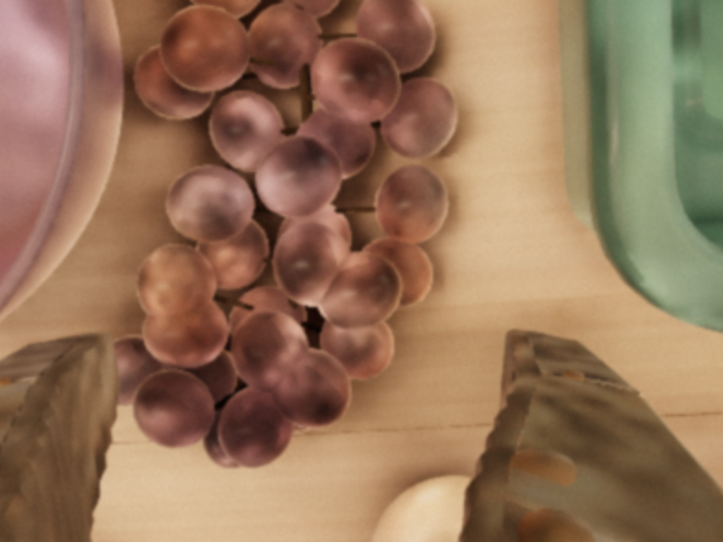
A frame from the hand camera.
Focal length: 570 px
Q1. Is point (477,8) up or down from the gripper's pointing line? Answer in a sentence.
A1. For pointing at point (477,8), the required vertical shift in the gripper frame is up.

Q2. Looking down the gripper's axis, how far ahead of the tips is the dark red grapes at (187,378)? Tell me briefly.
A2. Something like 19mm.

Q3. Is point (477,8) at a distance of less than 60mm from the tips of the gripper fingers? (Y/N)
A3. N

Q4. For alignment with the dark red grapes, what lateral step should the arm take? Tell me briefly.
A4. 37mm to the left, more or less.

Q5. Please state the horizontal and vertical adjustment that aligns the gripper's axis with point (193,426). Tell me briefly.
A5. 34mm to the left and 27mm down in the gripper's frame.

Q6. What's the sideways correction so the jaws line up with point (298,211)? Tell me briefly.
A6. For point (298,211): 5mm to the left.

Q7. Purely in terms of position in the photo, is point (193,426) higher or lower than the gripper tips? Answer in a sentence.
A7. In the photo, point (193,426) appears lower than the gripper tips.

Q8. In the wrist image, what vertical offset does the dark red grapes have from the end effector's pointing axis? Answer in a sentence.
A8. Move 18mm down.

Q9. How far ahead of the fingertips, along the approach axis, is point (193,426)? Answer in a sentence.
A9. It's 10mm.

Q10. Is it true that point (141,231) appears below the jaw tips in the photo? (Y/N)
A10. N.

